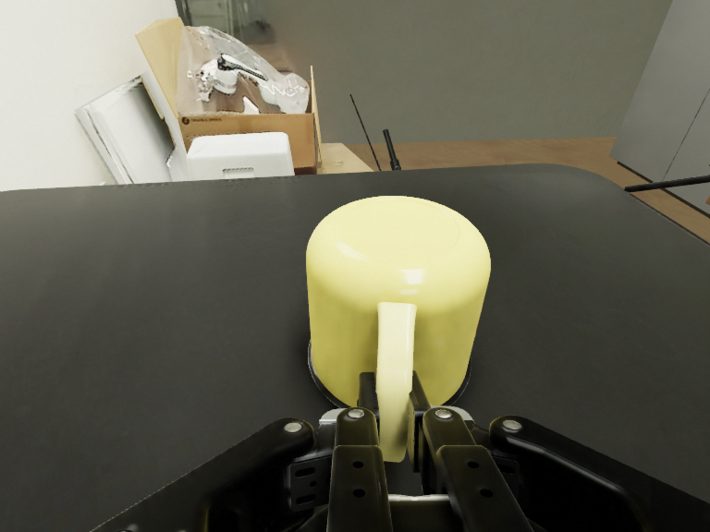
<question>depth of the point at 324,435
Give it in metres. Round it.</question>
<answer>0.12 metres</answer>
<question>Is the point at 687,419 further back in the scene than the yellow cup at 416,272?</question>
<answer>yes</answer>
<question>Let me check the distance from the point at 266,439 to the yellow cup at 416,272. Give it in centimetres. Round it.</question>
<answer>8 centimetres</answer>
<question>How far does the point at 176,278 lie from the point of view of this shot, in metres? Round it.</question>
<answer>0.29 metres</answer>
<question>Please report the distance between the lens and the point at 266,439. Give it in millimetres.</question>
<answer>104 millimetres</answer>
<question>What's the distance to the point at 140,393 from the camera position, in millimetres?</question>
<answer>206 millimetres</answer>
